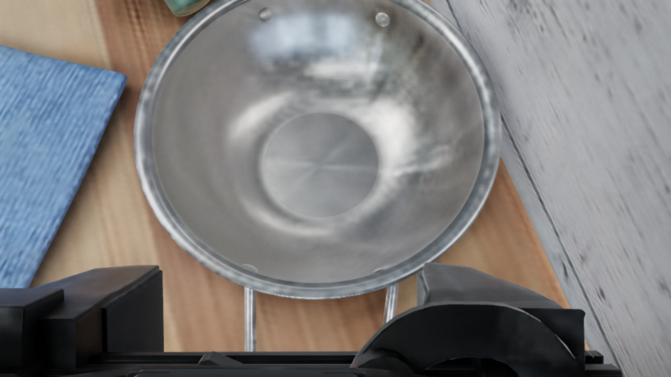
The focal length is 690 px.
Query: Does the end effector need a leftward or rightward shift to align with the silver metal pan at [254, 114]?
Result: left
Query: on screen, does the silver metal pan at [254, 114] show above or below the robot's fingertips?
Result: above
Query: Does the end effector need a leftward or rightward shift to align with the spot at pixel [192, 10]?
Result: left
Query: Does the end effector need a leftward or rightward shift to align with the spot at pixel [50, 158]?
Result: left
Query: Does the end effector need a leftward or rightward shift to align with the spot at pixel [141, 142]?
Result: left
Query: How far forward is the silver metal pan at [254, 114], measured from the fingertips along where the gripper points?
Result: 7.5 centimeters
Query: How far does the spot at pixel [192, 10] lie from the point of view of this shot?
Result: 22.8 centimeters
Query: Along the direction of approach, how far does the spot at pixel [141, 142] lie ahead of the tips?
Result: 4.1 centimeters
